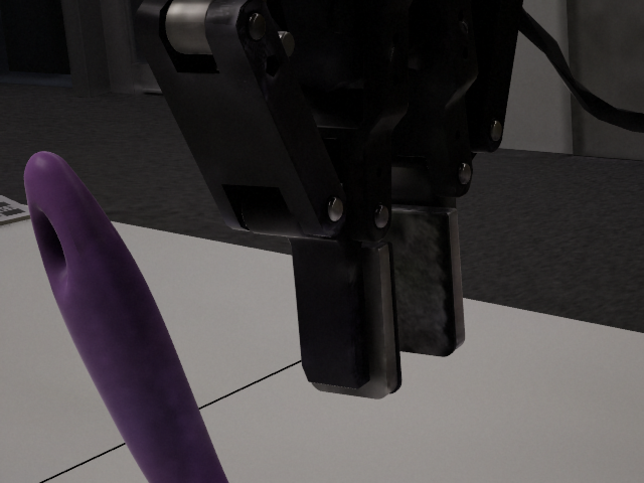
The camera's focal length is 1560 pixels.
[request] Camera-to-purple handled utensil at [131, 325] range?
[reply] That's 41 cm.
[request] Camera-to-spot at [35, 447] range?
[reply] That's 99 cm.
[request] Camera-to-spot at [20, 274] range?
[reply] That's 136 cm.
[request] Camera-to-spot at [295, 23] range?
[reply] That's 33 cm.
[request] Camera-to-spot at [471, 75] range?
[reply] That's 37 cm.
